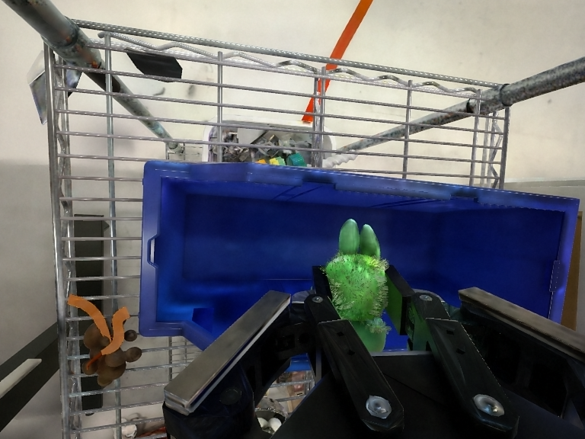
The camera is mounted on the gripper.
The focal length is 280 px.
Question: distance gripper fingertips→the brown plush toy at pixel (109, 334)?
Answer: about 9.5 inches

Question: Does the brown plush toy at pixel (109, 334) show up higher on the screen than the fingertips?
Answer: no

